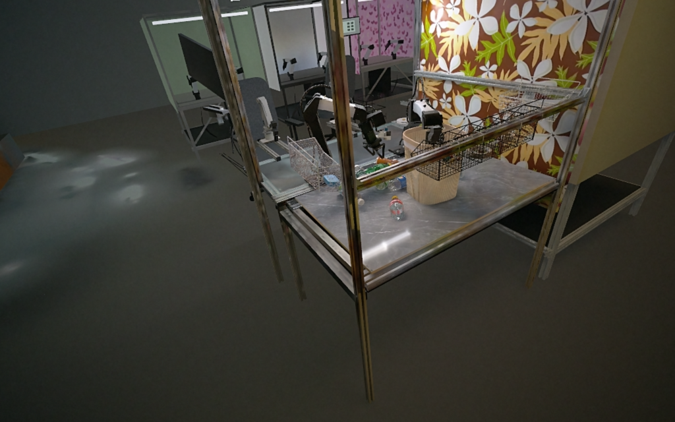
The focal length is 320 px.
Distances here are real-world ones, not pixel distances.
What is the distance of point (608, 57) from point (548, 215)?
74.5cm

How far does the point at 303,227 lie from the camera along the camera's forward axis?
149.1 centimetres

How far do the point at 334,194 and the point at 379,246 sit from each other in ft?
1.617

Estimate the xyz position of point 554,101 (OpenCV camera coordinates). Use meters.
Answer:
(0.970, -0.491, 1.414)

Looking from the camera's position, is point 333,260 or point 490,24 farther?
point 490,24

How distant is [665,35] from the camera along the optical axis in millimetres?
1417

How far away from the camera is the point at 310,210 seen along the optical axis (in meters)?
1.526

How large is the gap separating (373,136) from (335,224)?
0.528 metres

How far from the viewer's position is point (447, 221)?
133.4cm

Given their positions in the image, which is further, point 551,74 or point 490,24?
point 490,24

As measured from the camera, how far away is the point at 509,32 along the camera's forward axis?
1.521m

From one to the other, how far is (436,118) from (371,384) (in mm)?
1204

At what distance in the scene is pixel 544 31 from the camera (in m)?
1.394

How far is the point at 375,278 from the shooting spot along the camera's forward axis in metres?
1.131

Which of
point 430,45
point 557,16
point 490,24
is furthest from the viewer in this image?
point 430,45

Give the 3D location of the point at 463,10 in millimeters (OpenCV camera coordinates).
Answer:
(670, -1061, 1676)

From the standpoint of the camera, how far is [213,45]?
4.669ft
